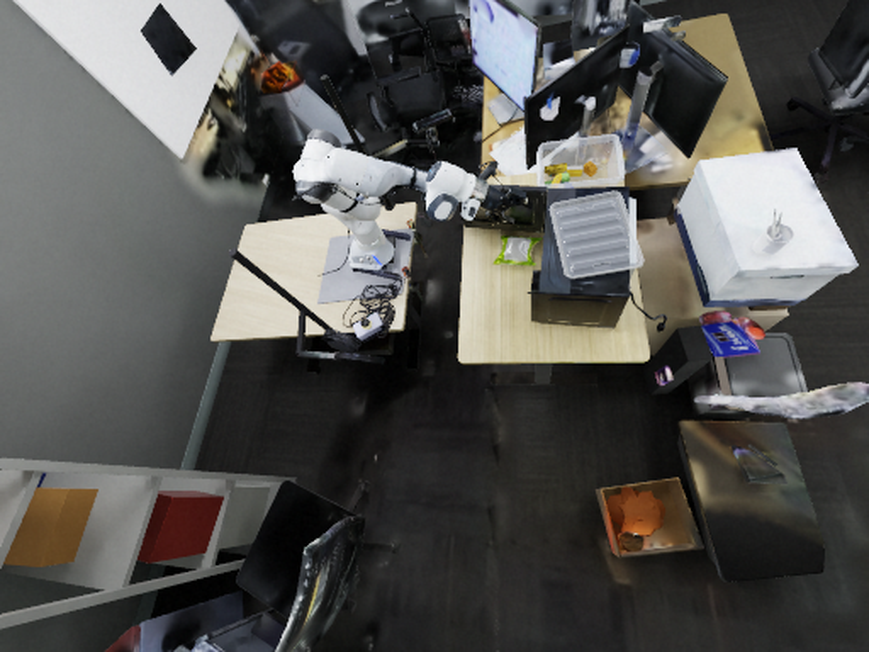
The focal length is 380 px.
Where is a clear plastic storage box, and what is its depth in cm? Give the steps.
Position in the image: (608, 146)
Edges: (536, 163), (622, 159)
Span in pixels = sqrt((622 - 536)^2 + (163 - 159)^2) = 86 px
Real span ≈ 32.7 cm
Distance = focal length * real span / span in pixels = 380 * 32.7 / 86 = 144.5 cm
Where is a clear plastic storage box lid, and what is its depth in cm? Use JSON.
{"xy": [611, 243], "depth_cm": 123.1}
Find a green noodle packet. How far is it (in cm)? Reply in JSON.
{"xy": [518, 247], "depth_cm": 155.1}
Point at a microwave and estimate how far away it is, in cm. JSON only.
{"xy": [562, 297], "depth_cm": 123.3}
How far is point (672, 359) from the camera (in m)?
1.708
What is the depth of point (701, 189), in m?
1.441
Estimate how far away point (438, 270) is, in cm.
273.4
